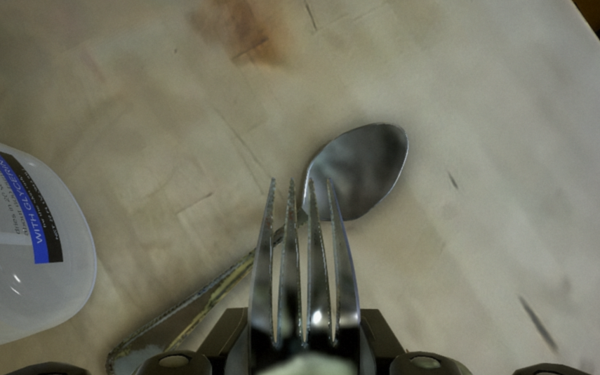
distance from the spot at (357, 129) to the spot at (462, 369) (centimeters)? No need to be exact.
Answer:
16 cm
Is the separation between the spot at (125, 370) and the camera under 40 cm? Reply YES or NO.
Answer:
YES
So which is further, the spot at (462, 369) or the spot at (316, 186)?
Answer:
the spot at (316, 186)
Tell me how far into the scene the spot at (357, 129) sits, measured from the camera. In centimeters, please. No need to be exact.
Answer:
23 cm
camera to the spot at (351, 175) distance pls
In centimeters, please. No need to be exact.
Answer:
23 cm
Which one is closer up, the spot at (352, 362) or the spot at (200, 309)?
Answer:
the spot at (352, 362)
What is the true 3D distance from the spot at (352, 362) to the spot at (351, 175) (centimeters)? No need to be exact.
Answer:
14 cm
